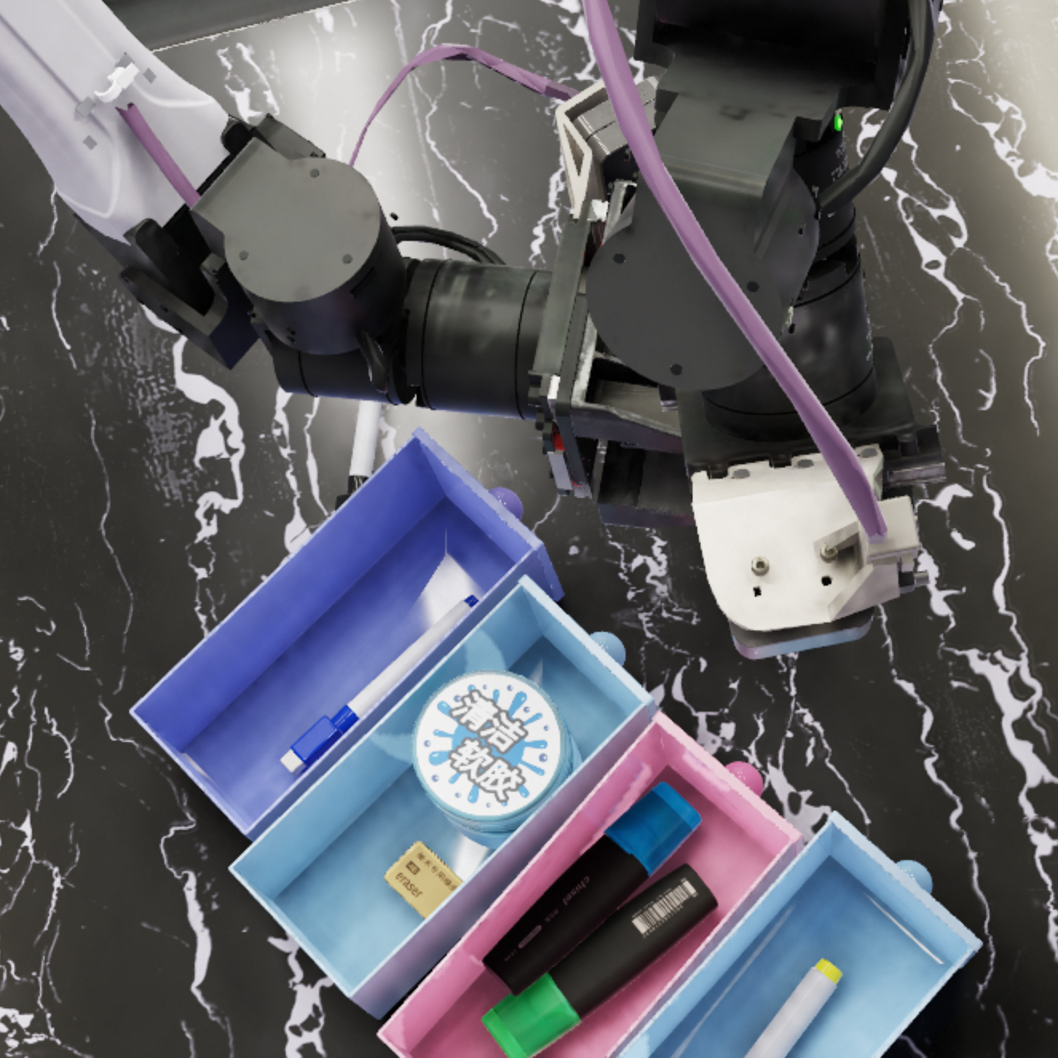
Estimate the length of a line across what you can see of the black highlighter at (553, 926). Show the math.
Physical size ≈ 7.4 cm
Opposite edges: (498, 982), (627, 853)
Size in pixels = √((627 − 498)² + (982 − 853)²) = 182 px
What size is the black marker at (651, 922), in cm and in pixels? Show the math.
Physical size ≈ 7.3 cm
Opposite edges: (565, 996), (702, 880)
Size in pixels = √((702 − 565)² + (996 − 880)²) = 180 px
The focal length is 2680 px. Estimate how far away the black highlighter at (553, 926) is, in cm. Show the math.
Depth = focal length × physical size / size in pixels = 2680 × 7.4 / 182 = 109.0 cm
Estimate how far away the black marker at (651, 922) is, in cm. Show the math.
Depth = focal length × physical size / size in pixels = 2680 × 7.3 / 180 = 108.7 cm
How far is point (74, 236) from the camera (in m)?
1.253
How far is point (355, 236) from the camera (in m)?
0.946
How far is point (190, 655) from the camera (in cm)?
110.6
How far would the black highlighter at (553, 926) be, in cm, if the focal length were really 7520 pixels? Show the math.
Depth = focal length × physical size / size in pixels = 7520 × 7.4 / 182 = 305.8 cm
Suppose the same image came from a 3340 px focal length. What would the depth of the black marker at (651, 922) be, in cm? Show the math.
Depth = focal length × physical size / size in pixels = 3340 × 7.3 / 180 = 135.5 cm
